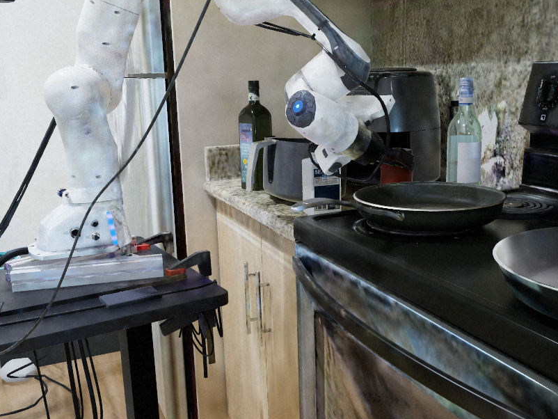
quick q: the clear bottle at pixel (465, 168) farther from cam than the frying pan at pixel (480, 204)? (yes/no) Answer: yes
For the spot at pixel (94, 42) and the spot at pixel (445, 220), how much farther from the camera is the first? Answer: 0.3m
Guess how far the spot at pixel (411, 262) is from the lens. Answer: 0.9m
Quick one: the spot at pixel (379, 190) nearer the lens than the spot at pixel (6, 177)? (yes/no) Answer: yes
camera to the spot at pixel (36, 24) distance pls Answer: 2.6m
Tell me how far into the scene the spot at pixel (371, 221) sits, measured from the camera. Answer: 1.1m
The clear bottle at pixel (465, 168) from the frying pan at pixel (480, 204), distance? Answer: 0.2m
